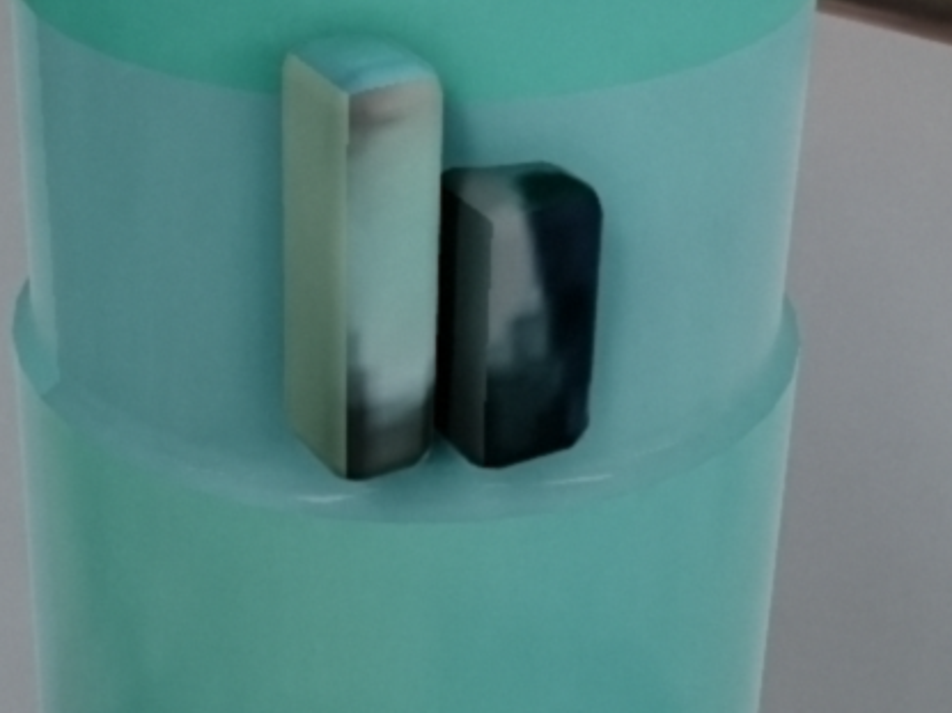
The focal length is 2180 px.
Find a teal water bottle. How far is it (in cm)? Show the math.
Location: (528, 507)
Edges: (25, 283), (783, 283)
Size in pixels = 783 - 25 = 758 px
True size ≈ 5.7 cm
Distance = focal length · true size / size in pixels = 2180 · 5.7 / 758 = 16.4 cm
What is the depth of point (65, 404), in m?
0.168
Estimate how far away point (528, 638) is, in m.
0.159
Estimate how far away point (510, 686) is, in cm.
16.1
